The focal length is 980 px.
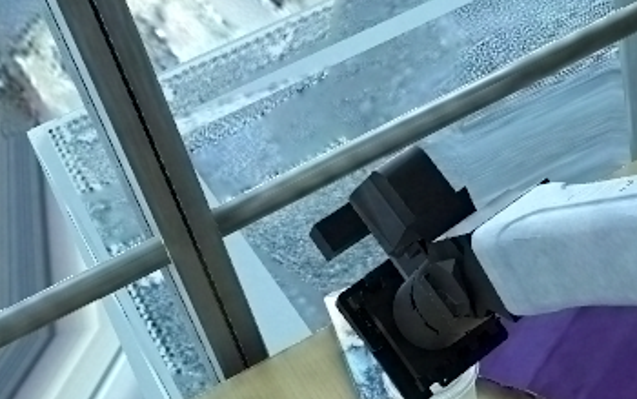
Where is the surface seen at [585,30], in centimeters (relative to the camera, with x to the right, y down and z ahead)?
(36.8, -23.3, 133.4)

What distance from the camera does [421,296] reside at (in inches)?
26.15

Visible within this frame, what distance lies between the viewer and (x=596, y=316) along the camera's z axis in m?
1.13

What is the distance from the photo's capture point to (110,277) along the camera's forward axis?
3.887 ft

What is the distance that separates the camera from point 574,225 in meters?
0.47

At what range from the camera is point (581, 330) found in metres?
1.12

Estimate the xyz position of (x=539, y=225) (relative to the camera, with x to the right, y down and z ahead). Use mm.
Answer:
(113, 13, 500)

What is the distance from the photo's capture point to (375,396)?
113.8 centimetres

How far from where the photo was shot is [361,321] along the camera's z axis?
2.454 feet

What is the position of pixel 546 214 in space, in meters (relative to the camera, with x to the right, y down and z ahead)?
(0.118, 0.007, 0.503)

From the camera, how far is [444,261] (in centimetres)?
57.7

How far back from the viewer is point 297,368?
4.023 ft

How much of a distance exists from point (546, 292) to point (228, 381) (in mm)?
777
